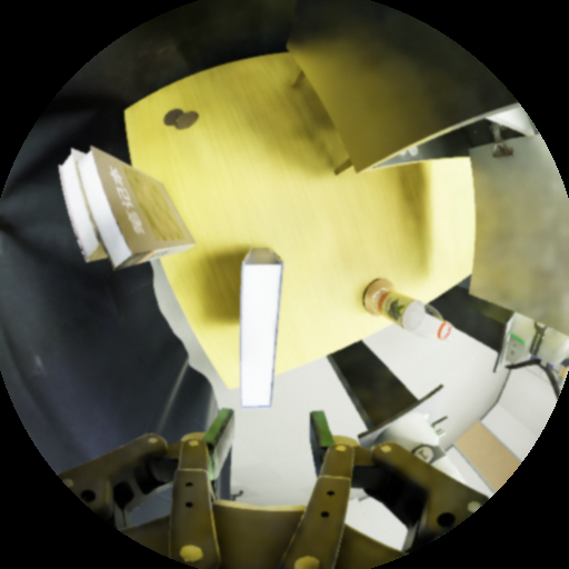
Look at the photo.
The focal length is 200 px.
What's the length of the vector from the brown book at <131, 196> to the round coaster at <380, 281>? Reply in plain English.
Looks like 51 centimetres.
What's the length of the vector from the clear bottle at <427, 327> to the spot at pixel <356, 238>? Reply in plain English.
Looks like 24 centimetres.
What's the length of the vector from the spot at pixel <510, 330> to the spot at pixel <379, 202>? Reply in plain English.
Looks like 63 centimetres.
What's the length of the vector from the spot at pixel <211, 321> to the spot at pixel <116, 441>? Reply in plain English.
Looks like 62 centimetres.
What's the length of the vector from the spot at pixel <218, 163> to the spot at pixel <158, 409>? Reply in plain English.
Looks like 98 centimetres.
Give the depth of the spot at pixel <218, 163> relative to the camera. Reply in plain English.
36 centimetres or so.
